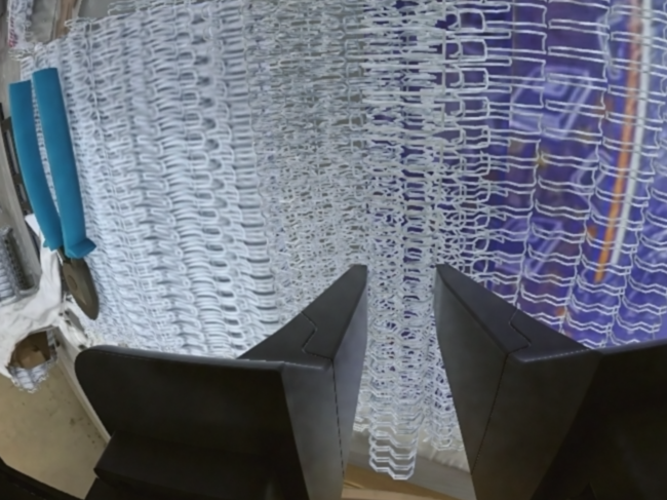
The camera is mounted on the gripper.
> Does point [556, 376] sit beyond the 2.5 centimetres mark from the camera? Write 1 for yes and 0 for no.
1
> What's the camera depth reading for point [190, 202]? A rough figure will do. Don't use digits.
Seventeen centimetres
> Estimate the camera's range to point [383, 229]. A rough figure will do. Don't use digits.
Ten centimetres
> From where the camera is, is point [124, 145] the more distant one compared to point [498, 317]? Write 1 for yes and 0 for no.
1
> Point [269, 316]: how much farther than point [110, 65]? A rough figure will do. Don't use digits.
Four centimetres
